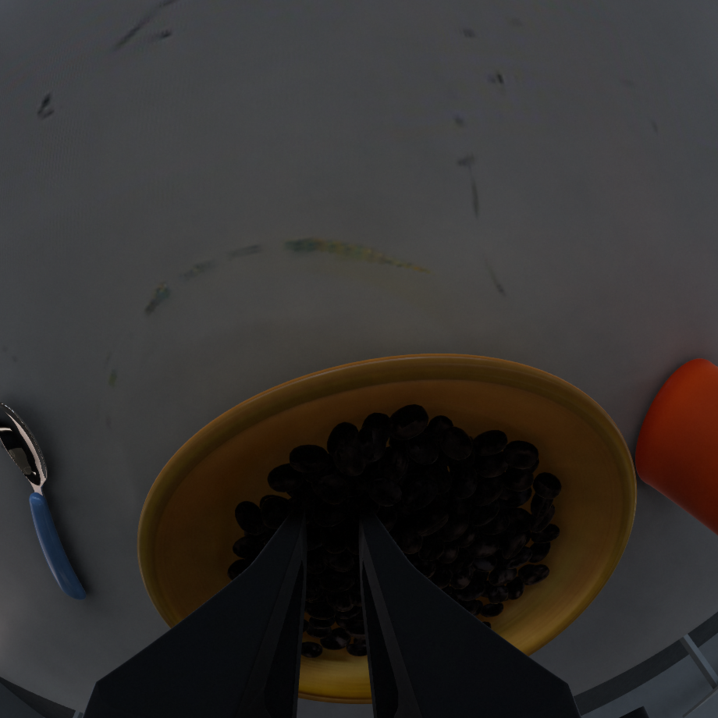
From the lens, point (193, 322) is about 114 millimeters away.
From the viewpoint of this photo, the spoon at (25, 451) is 122 millimeters away.
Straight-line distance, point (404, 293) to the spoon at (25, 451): 177 millimeters.
